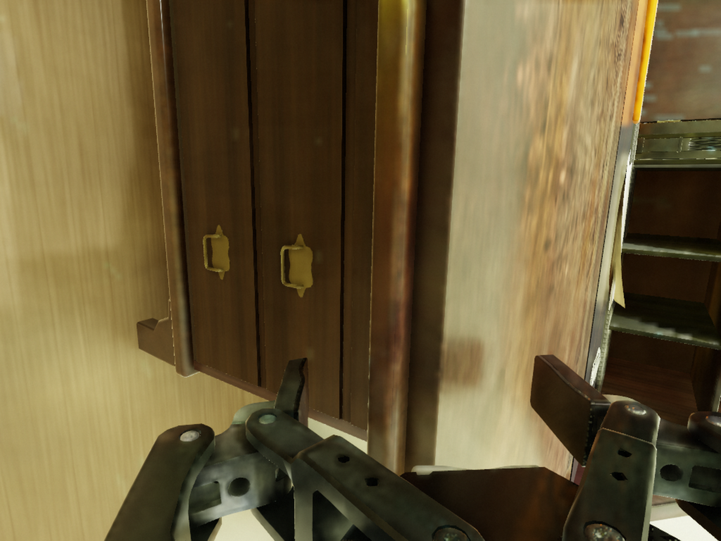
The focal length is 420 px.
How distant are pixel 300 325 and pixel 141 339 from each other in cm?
44.2

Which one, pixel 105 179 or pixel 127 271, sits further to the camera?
pixel 127 271

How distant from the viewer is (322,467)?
0.085 meters

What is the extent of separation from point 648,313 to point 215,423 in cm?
97.3

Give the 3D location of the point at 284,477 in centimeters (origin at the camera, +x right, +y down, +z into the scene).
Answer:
(-2.0, 5.4, 11.0)

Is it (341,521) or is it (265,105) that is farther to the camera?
(265,105)

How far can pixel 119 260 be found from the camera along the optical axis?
0.809 m

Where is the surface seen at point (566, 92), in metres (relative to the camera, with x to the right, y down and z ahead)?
(0.094, -0.081, 0.190)

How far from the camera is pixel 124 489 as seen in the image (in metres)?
0.882

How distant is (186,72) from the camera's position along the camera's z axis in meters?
0.651

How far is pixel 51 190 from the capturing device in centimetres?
70.0

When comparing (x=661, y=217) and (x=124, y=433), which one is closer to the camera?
(x=661, y=217)

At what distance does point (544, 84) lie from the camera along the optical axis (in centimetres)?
16.1

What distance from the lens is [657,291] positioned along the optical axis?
2.520 feet

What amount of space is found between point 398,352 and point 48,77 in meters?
0.831

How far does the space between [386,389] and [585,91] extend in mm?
199

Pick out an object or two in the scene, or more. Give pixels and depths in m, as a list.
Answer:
- drawer (208, 174): 0.663 m
- folded paper (615, 294): 0.513 m
- spatula (645, 50): 0.420 m

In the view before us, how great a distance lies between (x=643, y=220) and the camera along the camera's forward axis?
763mm
